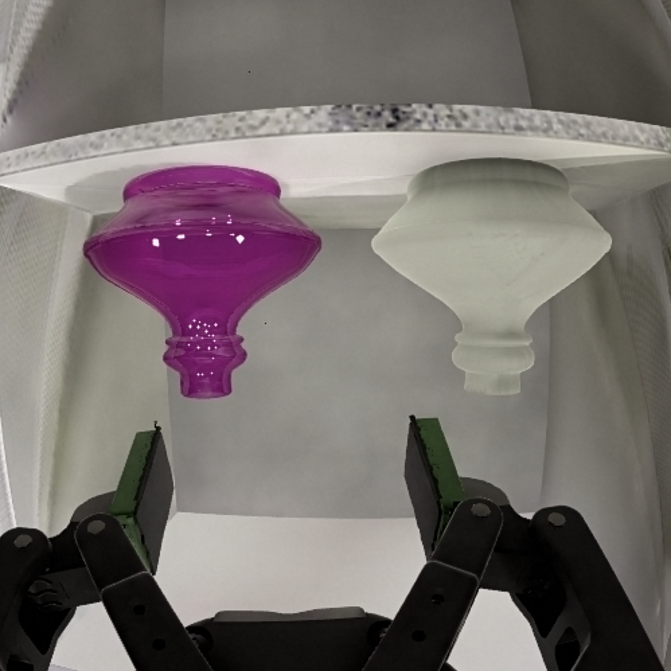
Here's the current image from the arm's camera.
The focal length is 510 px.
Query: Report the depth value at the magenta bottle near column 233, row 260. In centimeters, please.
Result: I'd say 24.8 cm.
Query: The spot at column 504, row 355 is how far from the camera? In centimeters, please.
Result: Around 27.6 cm.
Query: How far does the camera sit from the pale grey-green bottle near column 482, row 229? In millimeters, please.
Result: That's 229 mm.
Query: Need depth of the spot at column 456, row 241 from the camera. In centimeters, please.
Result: Looks like 23.9 cm.
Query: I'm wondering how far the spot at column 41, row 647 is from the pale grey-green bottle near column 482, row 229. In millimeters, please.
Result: roughly 232 mm
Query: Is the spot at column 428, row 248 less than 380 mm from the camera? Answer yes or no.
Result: yes
